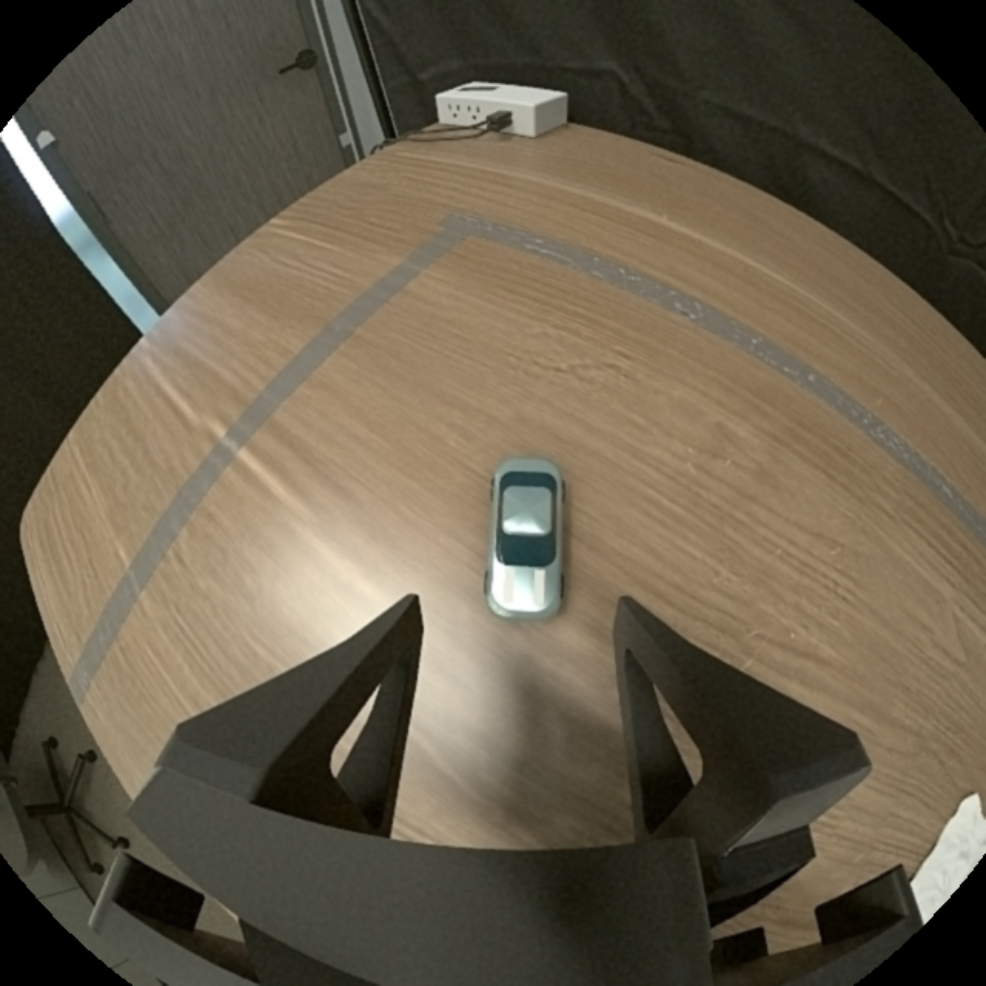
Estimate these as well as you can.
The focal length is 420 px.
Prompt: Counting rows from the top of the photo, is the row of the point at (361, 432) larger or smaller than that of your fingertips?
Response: Smaller.

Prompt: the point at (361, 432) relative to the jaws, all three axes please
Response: Left 8.2 centimetres, up 1.5 centimetres, forward 11.2 centimetres.

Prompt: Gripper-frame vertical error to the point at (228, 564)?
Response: Down 3.7 centimetres.

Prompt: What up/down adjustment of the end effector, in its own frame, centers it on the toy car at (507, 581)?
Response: Down 2.4 centimetres.

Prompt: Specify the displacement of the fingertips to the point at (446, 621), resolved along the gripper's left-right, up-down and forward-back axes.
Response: Left 2.9 centimetres, down 4.6 centimetres, forward 4.2 centimetres.

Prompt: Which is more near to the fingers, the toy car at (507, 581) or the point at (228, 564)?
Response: The toy car.

